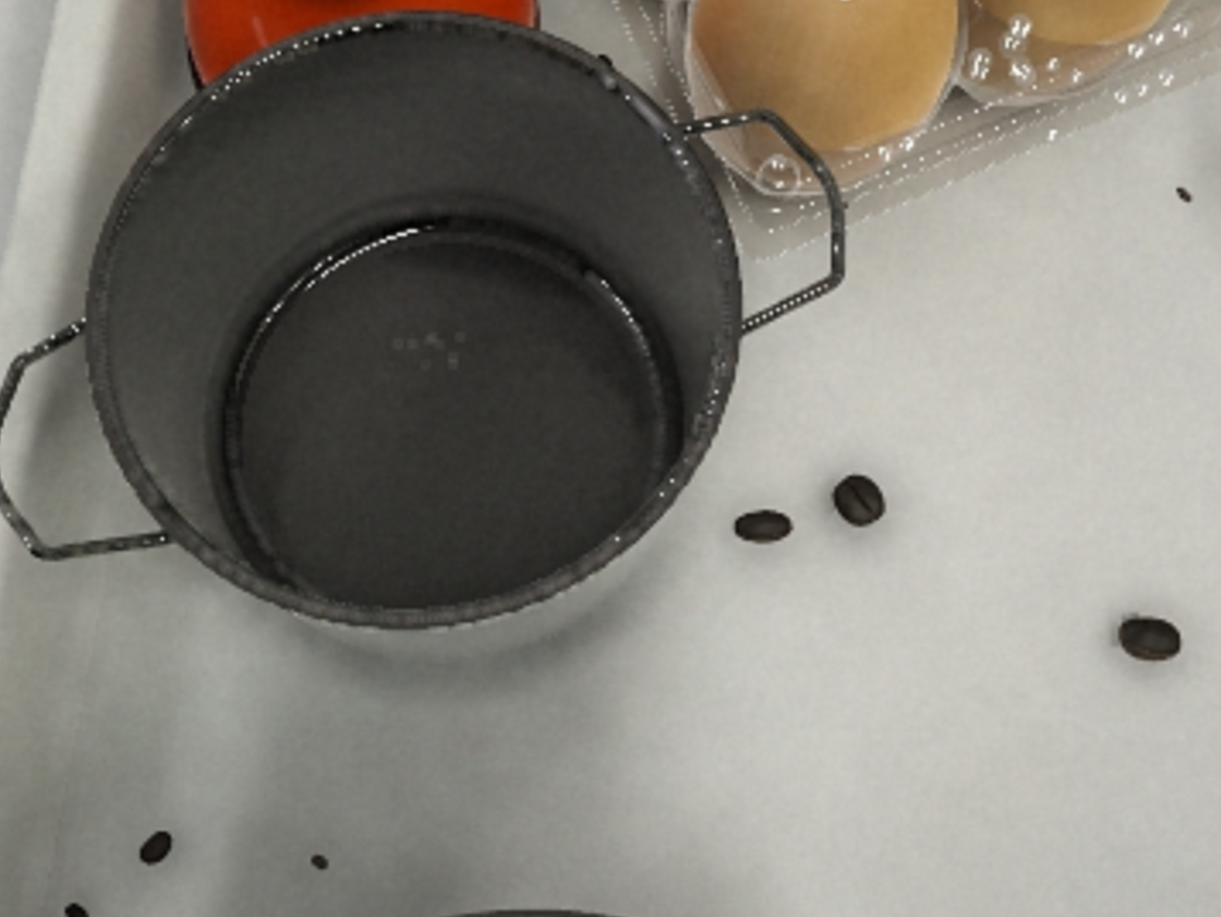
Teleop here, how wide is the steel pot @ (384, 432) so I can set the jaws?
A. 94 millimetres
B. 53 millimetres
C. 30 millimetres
A. 94 millimetres

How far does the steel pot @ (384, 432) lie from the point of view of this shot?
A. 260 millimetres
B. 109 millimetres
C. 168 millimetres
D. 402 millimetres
A. 260 millimetres

